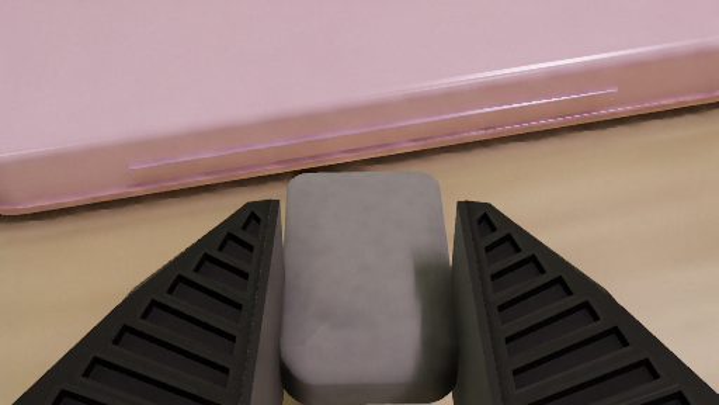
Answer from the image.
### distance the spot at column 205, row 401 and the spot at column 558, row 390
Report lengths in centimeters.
I'd say 3.7 centimeters.

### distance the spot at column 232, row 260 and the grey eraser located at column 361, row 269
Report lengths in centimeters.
I'd say 2.4 centimeters.

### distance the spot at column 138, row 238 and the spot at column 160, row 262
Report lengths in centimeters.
I'd say 0.8 centimeters.

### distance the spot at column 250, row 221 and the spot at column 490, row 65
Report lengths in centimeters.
I'd say 9.3 centimeters.

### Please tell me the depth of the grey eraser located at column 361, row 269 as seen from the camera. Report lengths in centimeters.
Its depth is about 12.1 centimeters.

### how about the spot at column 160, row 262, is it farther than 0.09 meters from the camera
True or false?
True

